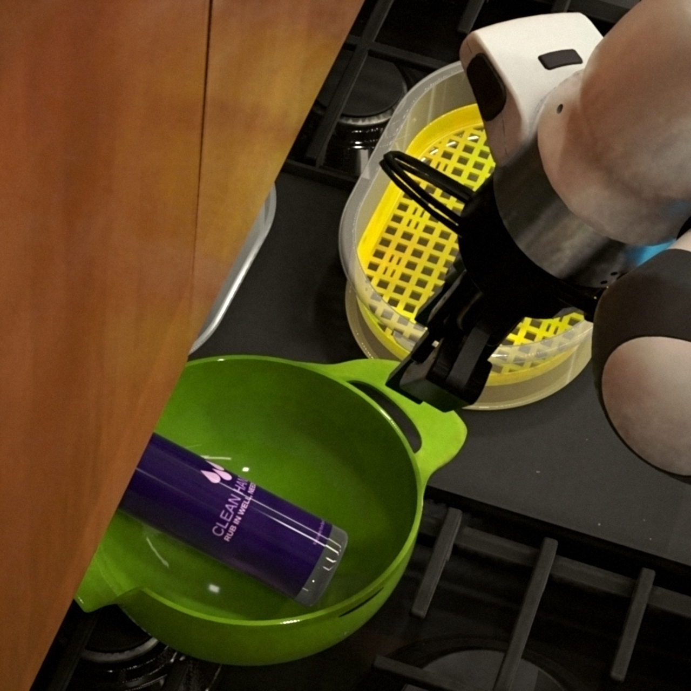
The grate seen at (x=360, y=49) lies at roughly 1.78 metres from the camera.
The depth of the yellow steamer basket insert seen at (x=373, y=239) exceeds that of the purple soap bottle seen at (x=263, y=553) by 0.22 metres.
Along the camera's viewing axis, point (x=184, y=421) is 1.49 metres out.
